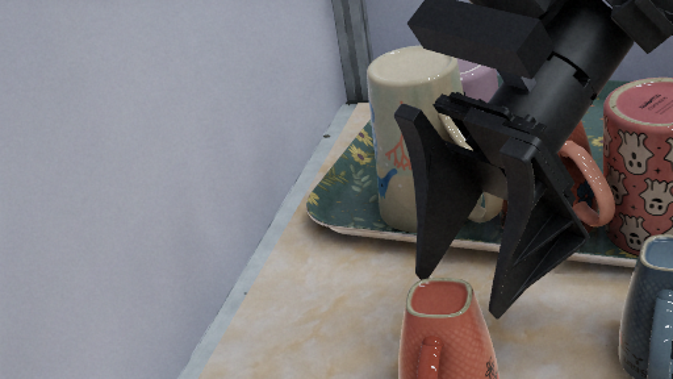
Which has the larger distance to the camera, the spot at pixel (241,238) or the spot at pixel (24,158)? The spot at pixel (241,238)
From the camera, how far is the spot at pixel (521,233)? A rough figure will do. Around 26 in
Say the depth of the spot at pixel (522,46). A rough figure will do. Around 24 in
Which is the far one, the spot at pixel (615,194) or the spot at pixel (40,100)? The spot at pixel (615,194)
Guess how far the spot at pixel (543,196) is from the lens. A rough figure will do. Around 26 in
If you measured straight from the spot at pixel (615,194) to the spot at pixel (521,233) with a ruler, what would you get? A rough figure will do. Around 8 in
